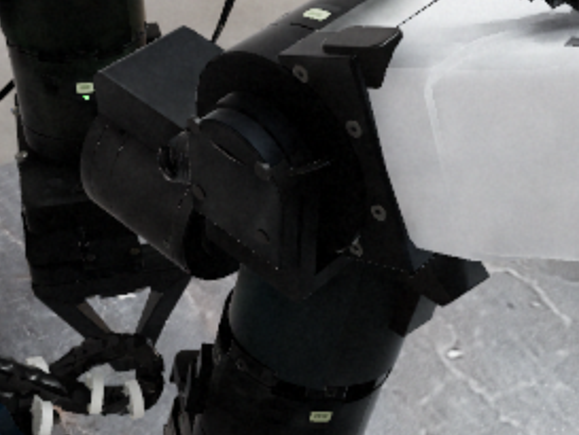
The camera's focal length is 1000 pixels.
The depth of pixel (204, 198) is 26.5 cm.
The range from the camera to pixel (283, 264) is 25.7 cm.
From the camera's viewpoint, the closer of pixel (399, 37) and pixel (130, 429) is pixel (399, 37).
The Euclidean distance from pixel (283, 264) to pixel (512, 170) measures 7.0 cm.
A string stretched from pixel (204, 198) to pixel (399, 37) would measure 7.3 cm.
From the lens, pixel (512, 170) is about 21.2 cm away.
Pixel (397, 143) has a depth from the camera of 22.6 cm.
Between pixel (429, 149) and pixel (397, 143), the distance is 0.9 cm.
